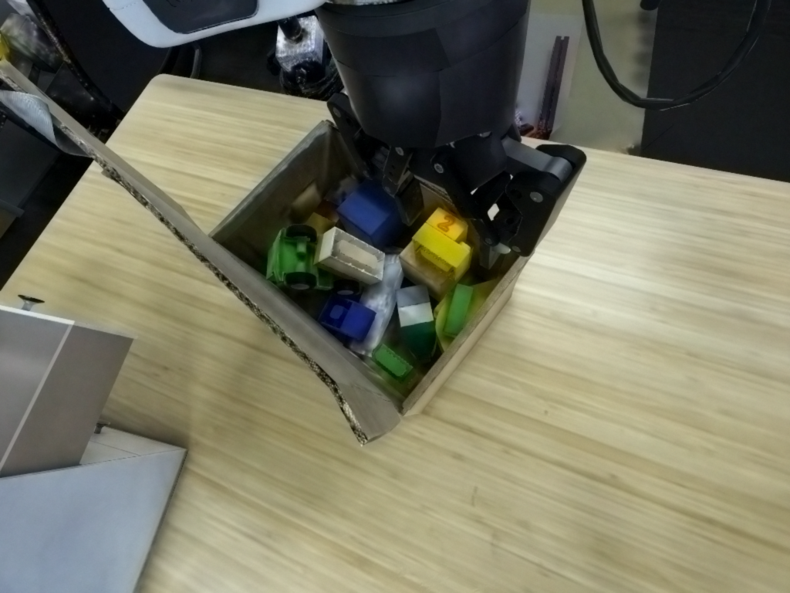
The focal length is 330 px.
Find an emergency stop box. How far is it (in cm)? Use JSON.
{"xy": [297, 45], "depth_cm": 60.5}
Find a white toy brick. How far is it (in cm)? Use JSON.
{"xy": [339, 262], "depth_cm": 30.9}
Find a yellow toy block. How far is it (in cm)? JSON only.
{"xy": [440, 253], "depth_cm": 27.9}
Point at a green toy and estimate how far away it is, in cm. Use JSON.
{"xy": [295, 259], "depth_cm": 32.4}
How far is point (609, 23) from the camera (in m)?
0.646
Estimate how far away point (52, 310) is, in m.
0.426
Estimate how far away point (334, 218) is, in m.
0.367
